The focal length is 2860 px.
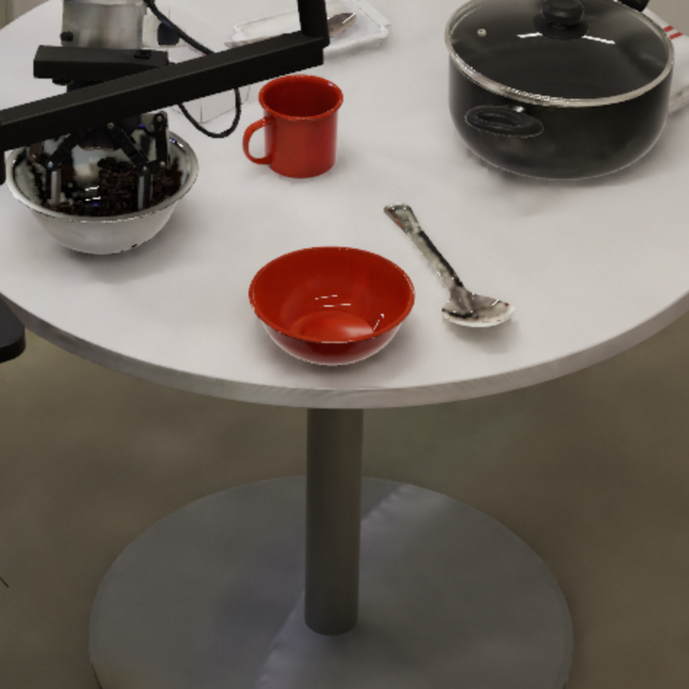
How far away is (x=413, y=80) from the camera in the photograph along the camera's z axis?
325.5 cm

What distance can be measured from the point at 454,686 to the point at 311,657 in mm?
179

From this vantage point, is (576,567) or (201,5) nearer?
(201,5)

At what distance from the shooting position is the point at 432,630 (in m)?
3.559

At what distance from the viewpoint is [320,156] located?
3.072 metres

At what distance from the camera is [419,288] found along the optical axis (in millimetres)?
2925

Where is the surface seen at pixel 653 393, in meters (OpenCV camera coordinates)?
(0.431, 0.068, 4.004)

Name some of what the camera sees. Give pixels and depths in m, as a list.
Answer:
- glass pot lid [505, 44]: 3.061 m
- red cup [298, 141]: 3.053 m
- black pot [503, 138]: 3.057 m
- red bowl [330, 295]: 2.889 m
- large silver spoon [467, 305]: 2.896 m

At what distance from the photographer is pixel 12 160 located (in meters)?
2.966

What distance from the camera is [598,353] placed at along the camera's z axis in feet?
9.385

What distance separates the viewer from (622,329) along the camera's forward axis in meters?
2.872

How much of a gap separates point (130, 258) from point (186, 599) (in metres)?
0.759

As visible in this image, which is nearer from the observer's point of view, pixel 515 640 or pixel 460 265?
pixel 460 265

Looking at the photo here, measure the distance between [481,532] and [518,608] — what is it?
6.05 inches

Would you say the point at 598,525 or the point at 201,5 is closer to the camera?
the point at 201,5

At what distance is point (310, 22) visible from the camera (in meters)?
2.221

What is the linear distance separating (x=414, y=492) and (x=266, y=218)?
0.852 meters

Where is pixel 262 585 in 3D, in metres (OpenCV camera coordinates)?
(-0.104, 0.304, 3.620)
